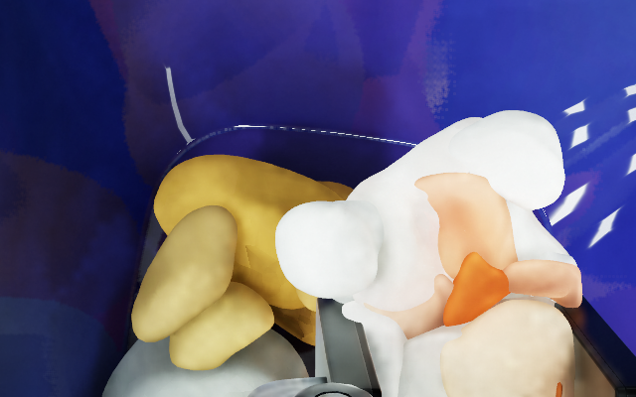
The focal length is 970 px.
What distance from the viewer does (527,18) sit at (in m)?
0.227

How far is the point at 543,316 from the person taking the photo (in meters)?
0.150

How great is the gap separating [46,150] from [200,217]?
0.043 meters

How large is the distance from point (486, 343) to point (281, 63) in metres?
0.110

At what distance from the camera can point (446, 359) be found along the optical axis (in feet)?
0.482

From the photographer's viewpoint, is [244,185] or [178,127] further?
[178,127]

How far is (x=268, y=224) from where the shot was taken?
0.194 metres

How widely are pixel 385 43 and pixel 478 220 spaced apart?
0.283 ft

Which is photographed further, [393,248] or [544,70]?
[544,70]

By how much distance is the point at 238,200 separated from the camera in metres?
0.194

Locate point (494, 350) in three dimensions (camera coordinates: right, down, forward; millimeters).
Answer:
(26, 23, 144)

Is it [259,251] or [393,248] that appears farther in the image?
[259,251]

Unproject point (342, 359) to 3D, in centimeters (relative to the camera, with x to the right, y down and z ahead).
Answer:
(0.4, 2.4, 14.1)

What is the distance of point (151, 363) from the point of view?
0.654 feet

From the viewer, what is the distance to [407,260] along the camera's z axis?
154 mm

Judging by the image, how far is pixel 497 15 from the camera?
0.228 metres

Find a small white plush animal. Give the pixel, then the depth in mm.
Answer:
(465, 213), 157 mm
